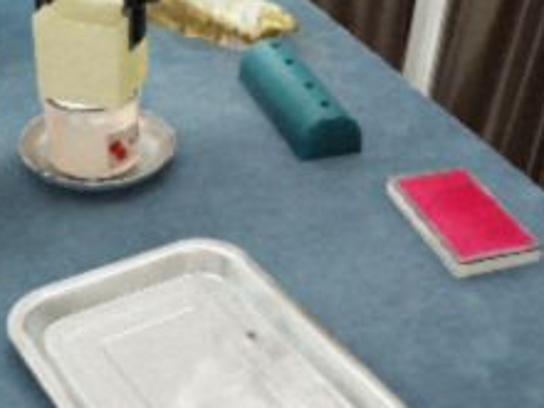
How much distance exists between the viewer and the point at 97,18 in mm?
748

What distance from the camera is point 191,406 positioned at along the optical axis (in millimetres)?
604

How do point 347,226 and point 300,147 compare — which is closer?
point 347,226

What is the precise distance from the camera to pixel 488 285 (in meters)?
0.732

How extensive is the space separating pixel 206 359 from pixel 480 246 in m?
0.243

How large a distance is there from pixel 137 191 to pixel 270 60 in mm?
215

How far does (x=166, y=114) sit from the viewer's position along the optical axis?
918 mm

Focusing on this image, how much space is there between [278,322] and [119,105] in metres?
0.229

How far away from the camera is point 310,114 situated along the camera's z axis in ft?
2.820

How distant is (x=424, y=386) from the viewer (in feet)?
2.084

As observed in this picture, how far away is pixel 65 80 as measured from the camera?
2.524 ft

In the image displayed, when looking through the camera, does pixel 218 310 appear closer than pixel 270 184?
Yes

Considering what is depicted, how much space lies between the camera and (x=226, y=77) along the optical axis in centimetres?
99.0

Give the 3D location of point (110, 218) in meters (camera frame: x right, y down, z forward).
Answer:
(-0.130, 0.012, 0.771)

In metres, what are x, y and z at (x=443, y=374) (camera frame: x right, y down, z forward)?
(0.116, 0.115, 0.646)

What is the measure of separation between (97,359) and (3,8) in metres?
0.595

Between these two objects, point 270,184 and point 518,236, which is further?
point 270,184
